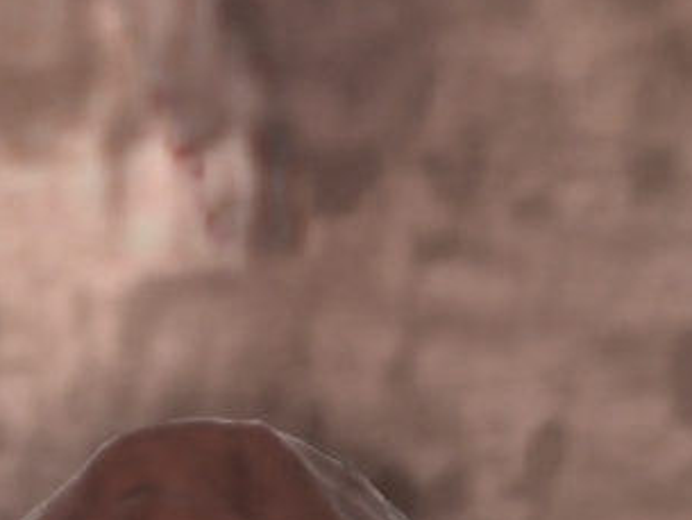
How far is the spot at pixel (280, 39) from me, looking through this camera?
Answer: 91 mm.
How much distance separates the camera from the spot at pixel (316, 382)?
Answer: 98 mm.
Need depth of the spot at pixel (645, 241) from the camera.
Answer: 98 mm.
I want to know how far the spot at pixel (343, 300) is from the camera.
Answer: 98 mm.
